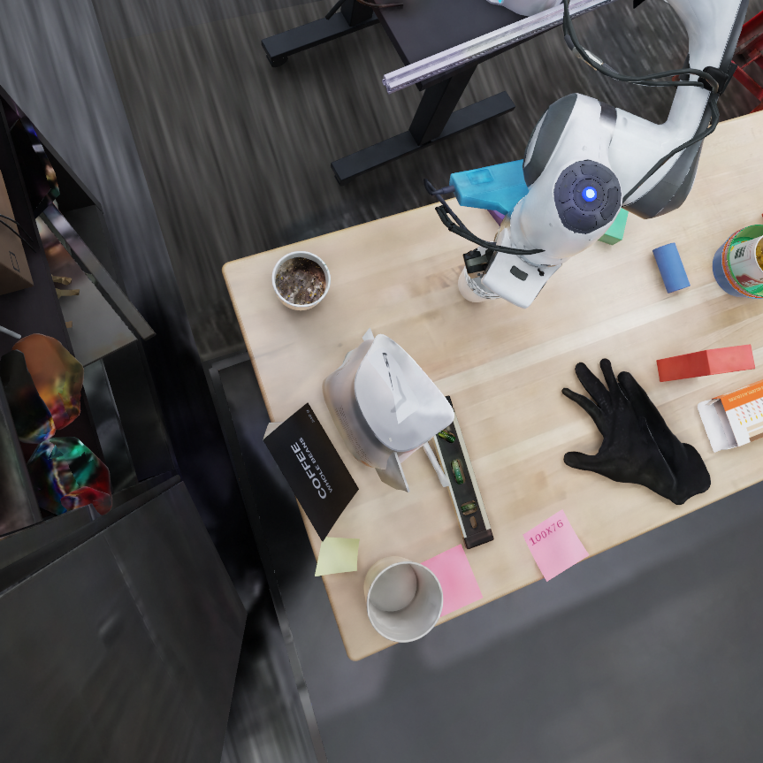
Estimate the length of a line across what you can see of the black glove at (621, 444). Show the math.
True span ≈ 14.8 cm
Edge pixels: (591, 471), (659, 412)
Span in the image = √((659 − 591)² + (471 − 412)²) = 90 px
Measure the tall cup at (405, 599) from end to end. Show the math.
True span ≈ 10.1 cm
Edge pixels: (365, 599), (442, 599)
Span in the image = 442 − 365 = 77 px
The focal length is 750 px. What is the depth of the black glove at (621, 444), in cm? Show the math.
Distance from the camera = focal length × true span / span in the image = 750 × 14.8 / 90 = 123.3 cm
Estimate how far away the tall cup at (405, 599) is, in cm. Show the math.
Distance from the camera = focal length × true span / span in the image = 750 × 10.1 / 77 = 98.4 cm
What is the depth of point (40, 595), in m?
0.78
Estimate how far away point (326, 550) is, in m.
1.06
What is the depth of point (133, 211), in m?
2.06
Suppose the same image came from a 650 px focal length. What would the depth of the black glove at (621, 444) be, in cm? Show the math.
Distance from the camera = focal length × true span / span in the image = 650 × 14.8 / 90 = 106.9 cm
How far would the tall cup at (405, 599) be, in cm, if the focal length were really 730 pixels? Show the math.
Distance from the camera = focal length × true span / span in the image = 730 × 10.1 / 77 = 95.8 cm
